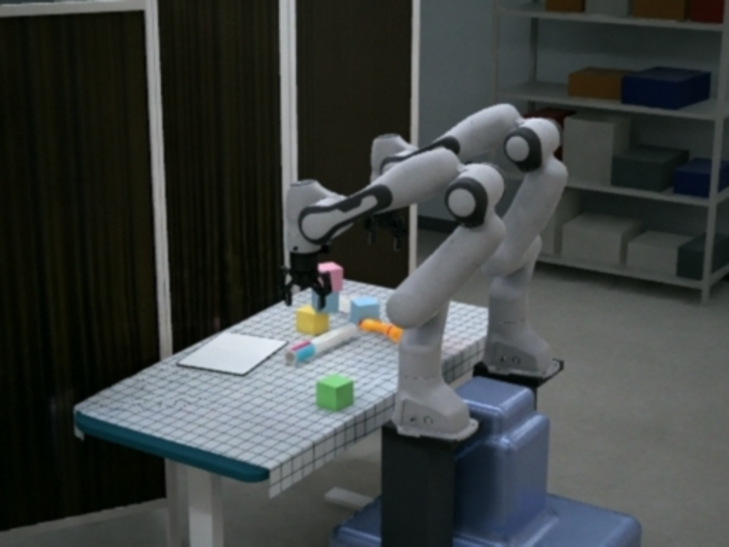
Range to the white board near (222, 352)? Tell me briefly.
=> Looks like 13 feet.
Is the blue foam cube near (358, 305) farther from the camera than the green foam cube near (338, 386), or is it the other way around? Tell me briefly.
=> It's the blue foam cube.
From the viewpoint of this shot, is point (543, 188) under 30 feet away?
=> Yes.
Estimate the real-world distance between point (543, 188) and the blue foam cube near (358, 305). Tell me briefly.
=> Somewhere around 3 feet.
Find the depth of the plastic wrap roll near (308, 348). Tell me briefly.
=> 13 feet.
